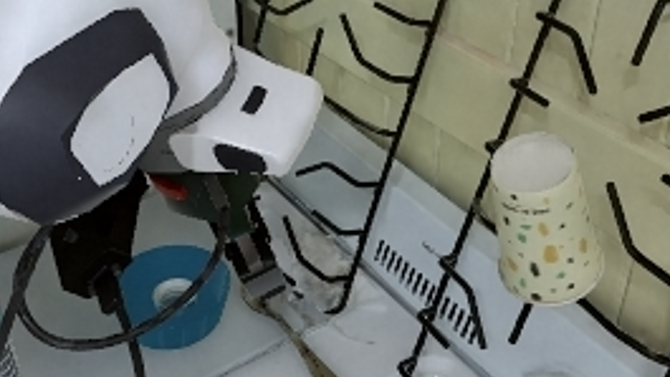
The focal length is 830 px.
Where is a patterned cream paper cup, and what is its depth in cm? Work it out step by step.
Position in the image: (542, 213)
Opposite edges: (540, 132), (554, 305)
Size in pixels = √((554 - 540)² + (305 - 132)²) = 174 px
Actual size ≈ 12.9 cm
Depth = focal length · actual size / size in pixels = 830 · 12.9 / 174 = 61.5 cm
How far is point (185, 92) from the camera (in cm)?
45.4
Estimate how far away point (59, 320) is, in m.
0.838
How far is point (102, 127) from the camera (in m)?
0.376
